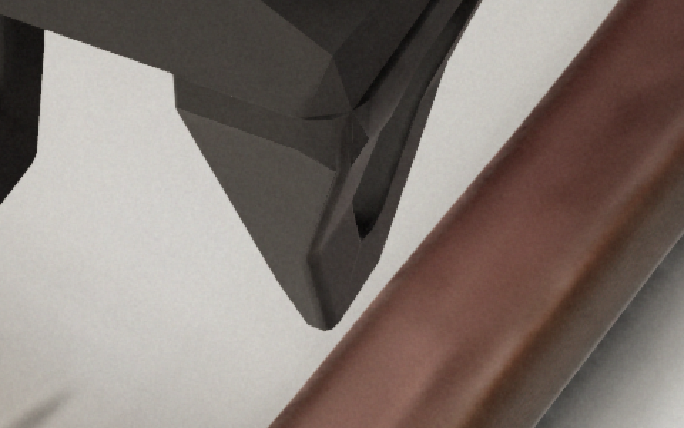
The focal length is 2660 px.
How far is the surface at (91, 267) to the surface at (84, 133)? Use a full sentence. Taking depth into account, the surface at (91, 267) and the surface at (84, 133) are 0.032 m apart.
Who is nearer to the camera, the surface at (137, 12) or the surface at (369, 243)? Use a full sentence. Out of the surface at (137, 12) and the surface at (369, 243), closest to the camera is the surface at (137, 12).
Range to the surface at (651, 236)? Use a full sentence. The picture puts the surface at (651, 236) at a depth of 0.427 m.
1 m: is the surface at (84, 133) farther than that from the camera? no
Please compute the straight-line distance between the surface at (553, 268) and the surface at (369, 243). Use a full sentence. distance from the surface at (553, 268) to the surface at (369, 243) is roughly 0.079 m
